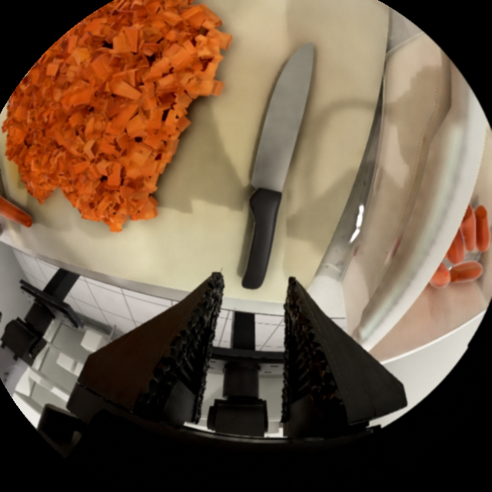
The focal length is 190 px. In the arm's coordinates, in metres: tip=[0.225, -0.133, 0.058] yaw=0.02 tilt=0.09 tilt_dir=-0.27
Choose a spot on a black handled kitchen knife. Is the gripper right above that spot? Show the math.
Black handled kitchen knife: at (260, 246)
Going straight down, the gripper lands at: (253, 242)
Error right in the picture ≈ 0.005 m
Error up in the picture ≈ -0.002 m
Picture right, in the arm's axes = (cos(yaw), sin(yaw)) = (cos(0.02), sin(0.02)) = (1.000, 0.020)
Picture up, in the arm's axes = (-sin(yaw), cos(yaw)) = (-0.020, 1.000)
Move = error right × picture right + error up × picture up = 0.005 × (1.000, 0.020) + (-0.002) × (-0.020, 1.000) = (0.005, -0.002) m
New position = tip + move = (0.225, -0.133) + (0.005, -0.002) = (0.230, -0.135) m
Length of the move = √(0.005² + (-0.002)²) = 0.005 m
Lined up (within 0.02 m)? 0.005 < 0.02, so yes
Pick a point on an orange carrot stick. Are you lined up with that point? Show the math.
Orange carrot stick: at (29, 221)
Going straight down, the gripper lands at: (253, 242)
Error right in the picture ≈ -0.267 m
Error up in the picture ≈ 0.021 m
Picture right, in the arm's axes = (cos(yaw), sin(yaw)) = (cos(0.02), sin(0.02)) = (1.000, 0.020)
Picture up, in the arm's axes = (-sin(yaw), cos(yaw)) = (-0.020, 1.000)
Move = error right × picture right + error up × picture up = -0.267 × (1.000, 0.020) + 0.021 × (-0.020, 1.000) = (-0.267, 0.016) m
New position = tip + move = (0.225, -0.133) + (-0.267, 0.016) = (-0.042, -0.117) m
Length of the move = √((-0.267)² + 0.016²) = 0.267 m
Lined up (within 0.02 m)? 0.267 ≥ 0.02, so no
